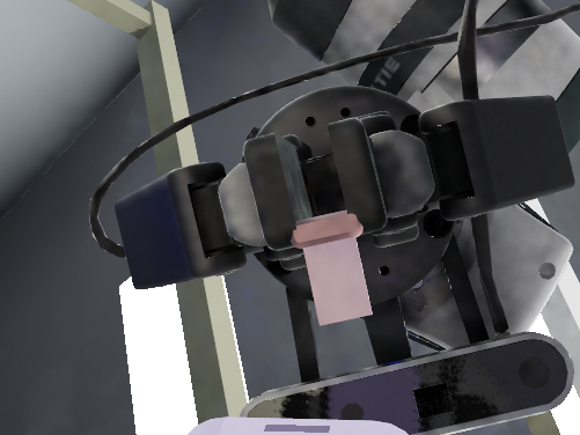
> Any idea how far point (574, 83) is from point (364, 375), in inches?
7.1 in.
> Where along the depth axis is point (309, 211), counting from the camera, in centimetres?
19.4 cm.
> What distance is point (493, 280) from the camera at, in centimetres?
30.4 cm.
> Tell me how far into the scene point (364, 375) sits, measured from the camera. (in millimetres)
309 mm.
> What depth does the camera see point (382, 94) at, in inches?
11.3 in.
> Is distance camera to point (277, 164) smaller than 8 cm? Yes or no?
No.
